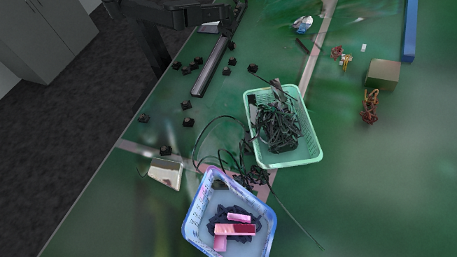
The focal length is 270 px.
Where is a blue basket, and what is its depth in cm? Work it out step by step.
Location: (244, 256)
Edges: (193, 198), (269, 253)
Span in pixels = sqrt((269 - 193)^2 + (253 - 198)^2) = 94 px
Real span ≈ 36.0 cm
Distance from the camera = focal length * real span / span in pixels = 270 * 36.0 / 94 = 103.4 cm
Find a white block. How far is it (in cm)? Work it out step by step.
Location: (160, 170)
Edges: (163, 183), (167, 160)
Span in pixels = sqrt((167 - 163)^2 + (183 - 160)^2) = 23 px
Real span ≈ 11.2 cm
Distance from the camera = focal length * real span / span in pixels = 270 * 11.2 / 23 = 131.5 cm
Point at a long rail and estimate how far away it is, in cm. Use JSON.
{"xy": [210, 62], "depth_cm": 158.5}
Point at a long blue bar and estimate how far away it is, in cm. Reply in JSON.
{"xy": [412, 18], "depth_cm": 154.5}
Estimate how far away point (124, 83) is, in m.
2.762
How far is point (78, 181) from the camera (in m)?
2.208
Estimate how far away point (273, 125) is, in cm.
120.2
